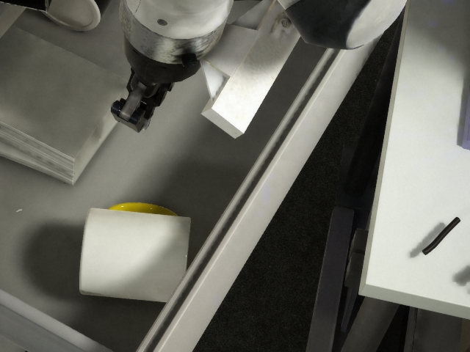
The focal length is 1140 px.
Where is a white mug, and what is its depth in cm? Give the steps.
Pixel: (131, 237)
Opposite edges: (81, 245), (187, 255)
Span in pixels = sqrt((187 - 81)^2 + (255 - 245)^2) = 106 px
Real span ≈ 9.5 cm
Distance from the camera = focal length * real span / span in pixels = 1140 * 9.5 / 106 = 102.2 cm
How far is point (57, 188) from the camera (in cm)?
113.5
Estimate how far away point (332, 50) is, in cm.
109.8
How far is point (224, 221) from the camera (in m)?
0.987
